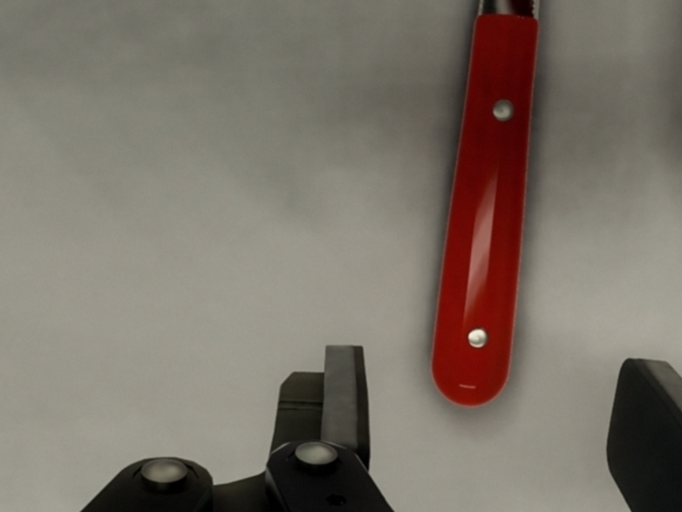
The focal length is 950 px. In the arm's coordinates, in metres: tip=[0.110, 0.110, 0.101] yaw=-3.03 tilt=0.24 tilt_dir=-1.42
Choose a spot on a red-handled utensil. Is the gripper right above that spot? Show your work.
Red-handled utensil: pixel (463, 311)
Going straight down, the gripper lands at: (450, 352)
Error right in the picture ≈ 0.002 m
Error up in the picture ≈ 0.010 m
Picture right, in the arm's axes = (cos(yaw), sin(yaw)) = (cos(-3.03), sin(-3.03)) = (-0.994, -0.111)
Picture up, in the arm's axes = (-sin(yaw), cos(yaw)) = (0.111, -0.994)
Move = error right × picture right + error up × picture up = 0.002 × (-0.994, -0.111) + 0.010 × (0.111, -0.994) = (-0.001, -0.010) m
Goal = tip + move = (0.110, 0.110) + (-0.001, -0.010) = (0.109, 0.100) m
Length of the move = √((-0.001)² + (-0.010)²) = 0.010 m
Lined up (within 0.02 m)? 0.010 < 0.02, so yes
